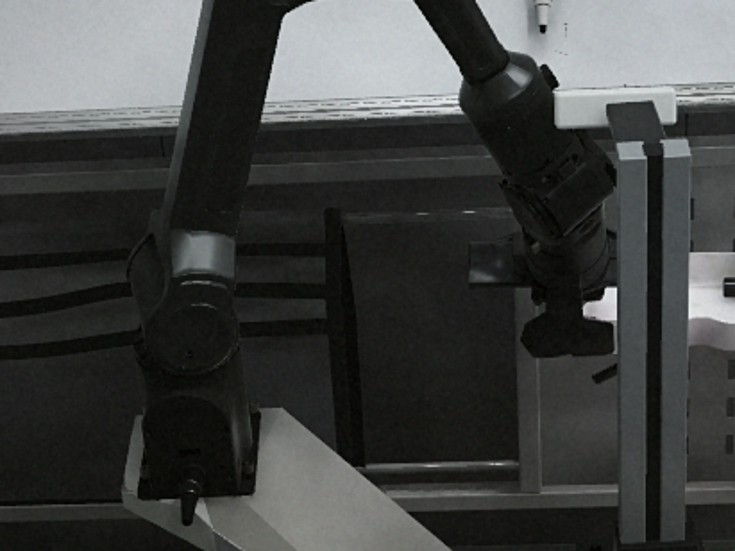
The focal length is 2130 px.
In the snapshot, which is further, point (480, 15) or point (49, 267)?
point (49, 267)

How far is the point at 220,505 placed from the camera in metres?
1.431

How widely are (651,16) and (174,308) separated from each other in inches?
20.57

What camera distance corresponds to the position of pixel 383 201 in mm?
2151

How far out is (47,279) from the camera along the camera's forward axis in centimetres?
181.1

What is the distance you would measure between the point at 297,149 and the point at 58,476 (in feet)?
1.388

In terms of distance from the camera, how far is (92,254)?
5.890 ft

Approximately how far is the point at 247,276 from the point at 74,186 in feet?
0.540

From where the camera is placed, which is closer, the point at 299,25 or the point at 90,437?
the point at 299,25

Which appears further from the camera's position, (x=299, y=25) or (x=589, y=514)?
(x=589, y=514)

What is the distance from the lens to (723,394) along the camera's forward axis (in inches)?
73.29

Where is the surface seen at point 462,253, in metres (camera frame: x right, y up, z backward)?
(0.097, 0.023, -2.181)

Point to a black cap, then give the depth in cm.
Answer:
(732, 287), 162.9 cm

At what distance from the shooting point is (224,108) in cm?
132.4

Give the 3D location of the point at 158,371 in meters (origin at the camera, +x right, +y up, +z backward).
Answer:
(-0.138, -0.063, -1.402)

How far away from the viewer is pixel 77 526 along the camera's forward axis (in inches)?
94.09

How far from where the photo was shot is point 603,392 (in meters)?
1.865

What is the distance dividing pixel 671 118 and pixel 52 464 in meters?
0.799
